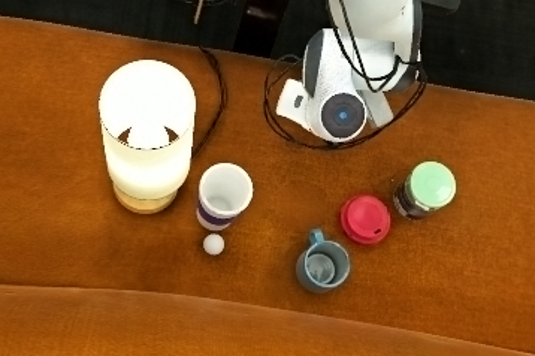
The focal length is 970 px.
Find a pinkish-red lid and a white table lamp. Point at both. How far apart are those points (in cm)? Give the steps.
Pinkish-red lid: pixel (363, 217), depth ~ 178.3 cm
White table lamp: pixel (124, 97), depth ~ 155.2 cm
Gap in the image plane ~ 46.1 cm
Depth gap = 178.3 - 155.2 = 23.1 cm
Straight-line distance = sqrt(gap in the image plane**2 + depth gap**2) = sqrt(46.1**2 + 23.1**2) = 51.6 cm
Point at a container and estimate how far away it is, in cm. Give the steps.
Pixel: (417, 213)
Edges: (397, 184), (425, 218)
Size in the image = sqrt((425 - 397)**2 + (218 - 184)**2) = 44 px
Actual size ~ 8.1 cm
Depth = focal length * actual size / size in the image = 970 * 8.1 / 44 = 178.6 cm
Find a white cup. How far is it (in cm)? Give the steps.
Pixel: (220, 181)
Edges: (197, 196), (252, 196)
Size in the image = 252 - 197 = 55 px
Actual size ~ 9.3 cm
Depth = focal length * actual size / size in the image = 970 * 9.3 / 55 = 164.0 cm
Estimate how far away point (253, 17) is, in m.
1.941
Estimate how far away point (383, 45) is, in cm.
151.3
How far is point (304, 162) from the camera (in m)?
1.836
